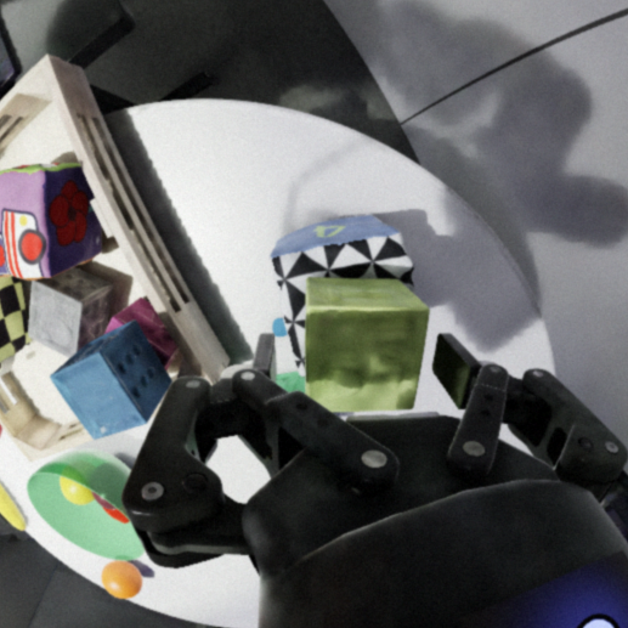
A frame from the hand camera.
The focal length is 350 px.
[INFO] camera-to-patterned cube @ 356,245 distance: 19.0 cm
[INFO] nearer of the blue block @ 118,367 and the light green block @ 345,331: the light green block
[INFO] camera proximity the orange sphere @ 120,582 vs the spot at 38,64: the spot at 38,64
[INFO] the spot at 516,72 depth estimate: 45.0 cm
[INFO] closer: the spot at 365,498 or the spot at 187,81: the spot at 365,498
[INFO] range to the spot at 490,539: 3.3 cm
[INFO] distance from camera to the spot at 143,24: 95.9 cm
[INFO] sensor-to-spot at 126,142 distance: 23.2 cm
